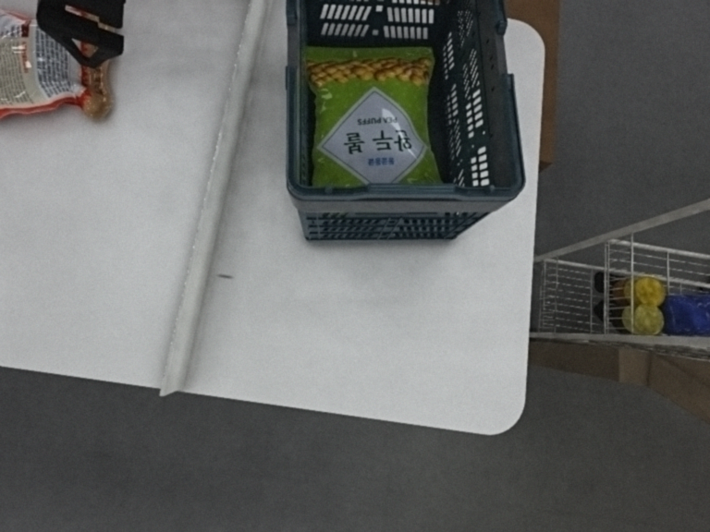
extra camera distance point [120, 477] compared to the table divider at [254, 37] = 22 inches
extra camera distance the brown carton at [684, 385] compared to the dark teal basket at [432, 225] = 12 inches
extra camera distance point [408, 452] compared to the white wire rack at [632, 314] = 13 inches
